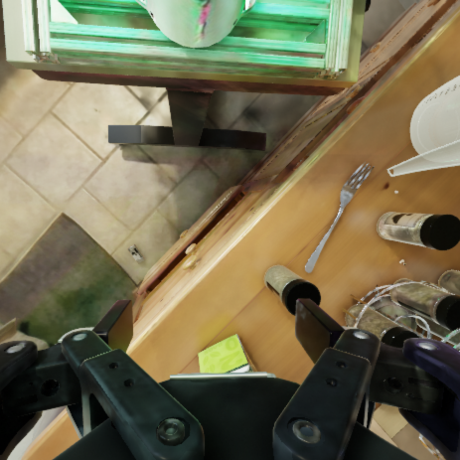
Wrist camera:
Q: how far are the fingertips from the silver wire spice rack seen at (406, 321) in centimeters? Tell me briefly.
Estimated at 43.3 cm.
what sideways move puts the gripper in line with the plastic measuring jug seen at (452, 122) in centimeters? Tell me briefly.
For the plastic measuring jug seen at (452, 122): 29.4 cm right.
Find the gripper displacement, left-right and up-down in the camera view, that aligns it with the silver fork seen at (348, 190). Use centimeters. Tell me briefly.
21.3 cm right and 8.2 cm up.
